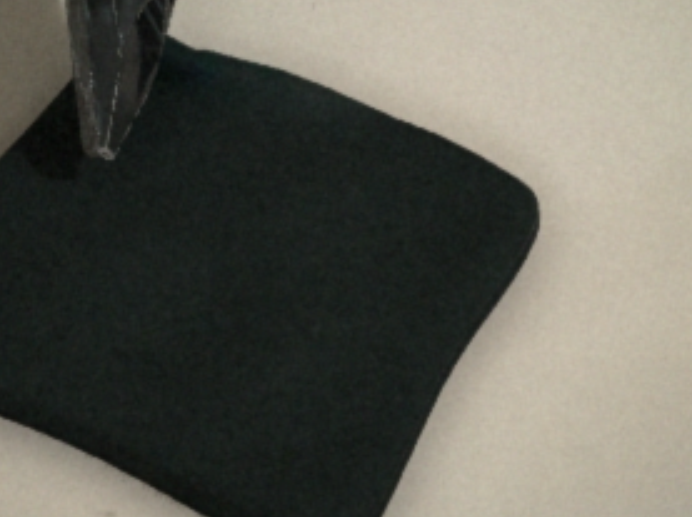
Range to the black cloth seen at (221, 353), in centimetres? Roughly 56.3 centimeters from the viewpoint.
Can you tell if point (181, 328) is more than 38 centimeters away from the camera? yes
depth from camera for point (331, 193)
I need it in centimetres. 59.5 centimeters.
